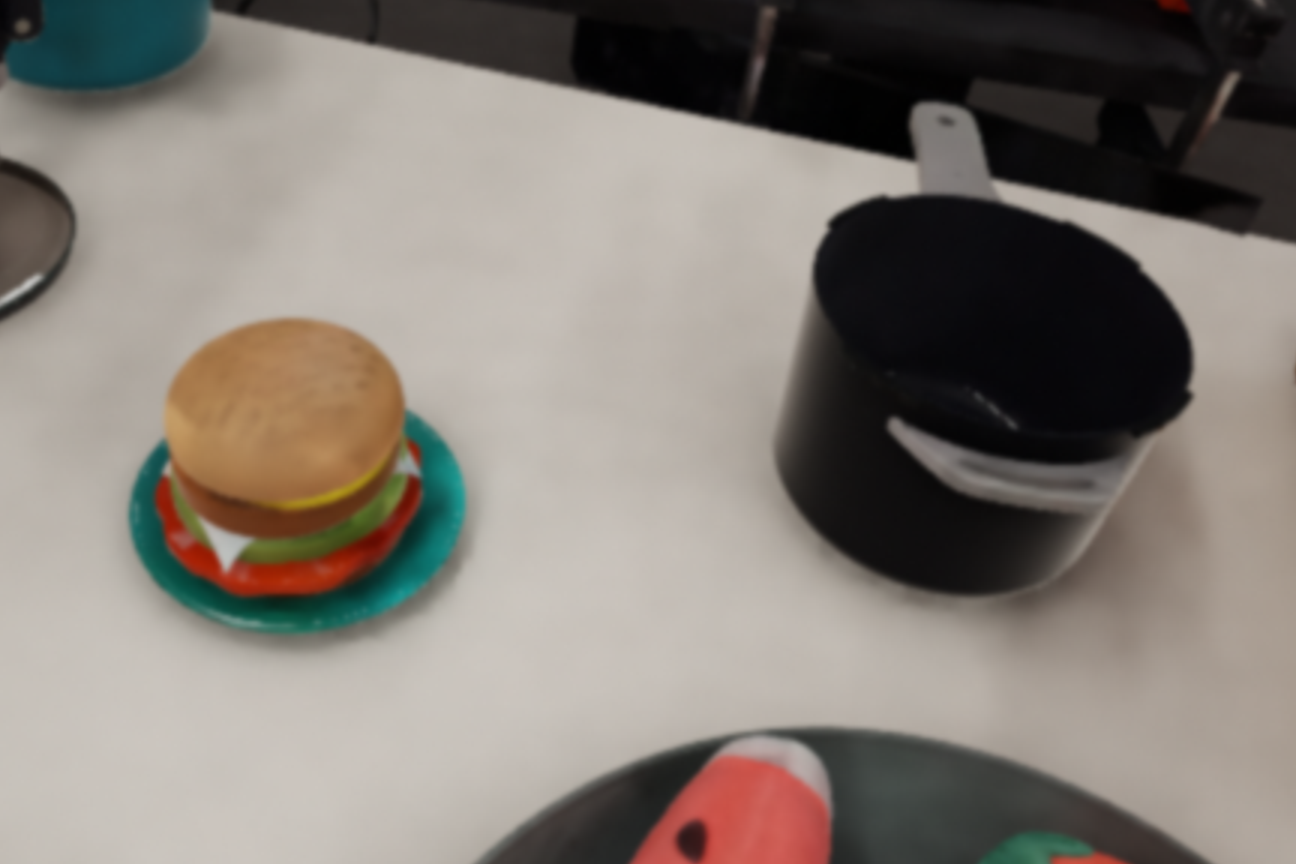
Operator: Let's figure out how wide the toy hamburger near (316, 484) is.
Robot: approx. 7.4 centimetres
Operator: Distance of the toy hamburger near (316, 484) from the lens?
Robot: approx. 34.2 centimetres
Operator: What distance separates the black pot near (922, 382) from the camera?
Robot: approx. 47.4 centimetres
